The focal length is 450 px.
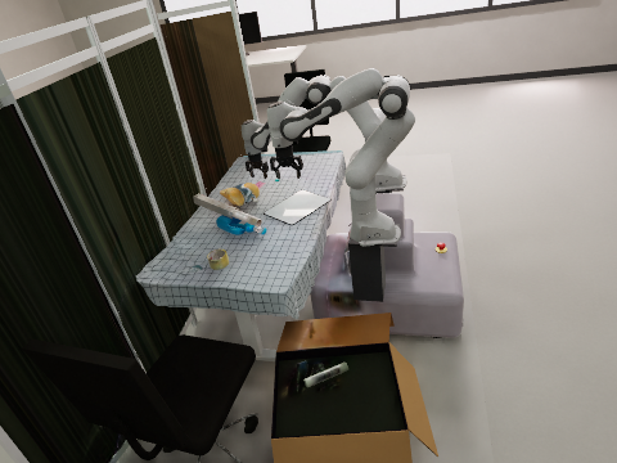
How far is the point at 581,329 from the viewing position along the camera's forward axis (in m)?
2.296

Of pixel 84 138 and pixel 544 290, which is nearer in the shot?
pixel 84 138

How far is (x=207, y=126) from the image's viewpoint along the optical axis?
10.212ft

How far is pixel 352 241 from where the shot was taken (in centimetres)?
203.2

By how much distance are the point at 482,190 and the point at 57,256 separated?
2.992m

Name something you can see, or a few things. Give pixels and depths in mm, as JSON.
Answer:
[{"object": "office chair", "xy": [190, 374], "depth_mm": 1746}, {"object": "whiteboard", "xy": [300, 203], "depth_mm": 2388}, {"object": "carton", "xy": [369, 422], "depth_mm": 1649}, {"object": "blue bottle", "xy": [237, 228], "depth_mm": 2173}, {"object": "yellow plush toy", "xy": [246, 194], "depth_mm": 2486}]

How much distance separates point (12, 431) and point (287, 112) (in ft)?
5.028

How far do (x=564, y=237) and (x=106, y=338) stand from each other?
2703mm

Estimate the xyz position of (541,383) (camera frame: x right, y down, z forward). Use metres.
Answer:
(1.024, 0.671, 2.066)

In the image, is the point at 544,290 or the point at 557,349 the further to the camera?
the point at 544,290

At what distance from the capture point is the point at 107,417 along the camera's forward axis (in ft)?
4.651

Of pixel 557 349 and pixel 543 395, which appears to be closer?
pixel 543 395

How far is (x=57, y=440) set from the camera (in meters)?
1.651

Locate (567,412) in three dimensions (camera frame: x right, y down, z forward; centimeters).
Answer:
(106.4, 74.5, 194.1)

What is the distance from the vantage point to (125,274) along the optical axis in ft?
6.496

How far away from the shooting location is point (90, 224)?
5.780ft

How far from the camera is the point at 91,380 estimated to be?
1247 mm

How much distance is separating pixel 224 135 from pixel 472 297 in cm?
192.6
